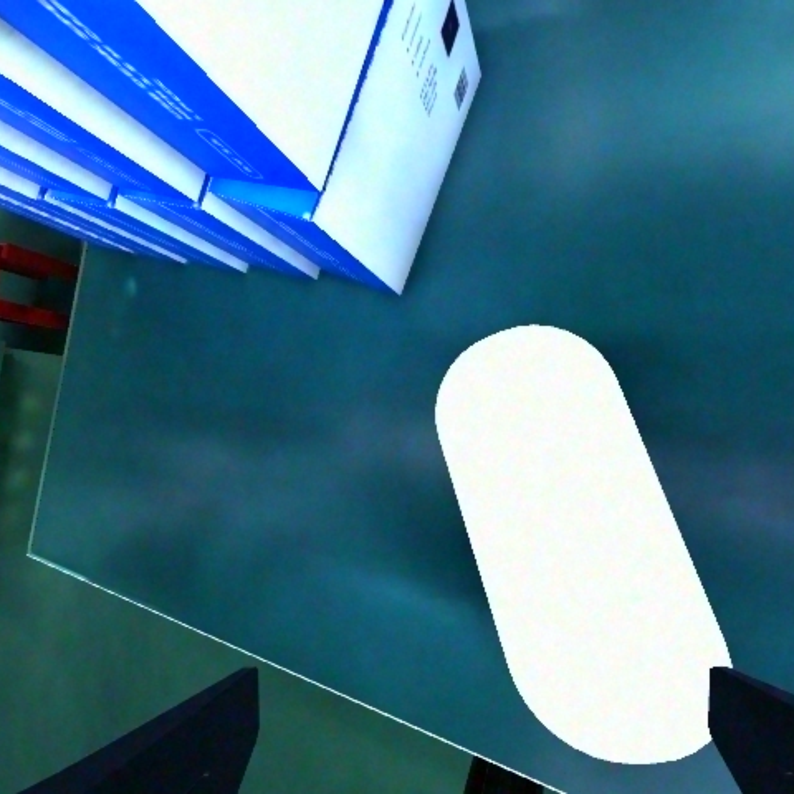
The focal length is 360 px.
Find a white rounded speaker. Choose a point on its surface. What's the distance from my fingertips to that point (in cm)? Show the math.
Where the fingertips would meet: at (483, 696), depth ≈ 7.1 cm
White rounded speaker: at (520, 425), depth ≈ 15.2 cm
Ahead = object depth − fingertip depth = 15.2 − 7.1 = 8.1 cm
Right of the fingertips ≈ 2.6 cm
Down from the fingertips ≈ -4.7 cm
Distance = √(ahead² + right² + down²) = √(8.1² + 2.6² + (-4.7)²) = 9.7 cm
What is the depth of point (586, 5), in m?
0.252
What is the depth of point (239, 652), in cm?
121.8
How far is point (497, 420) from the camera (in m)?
0.155
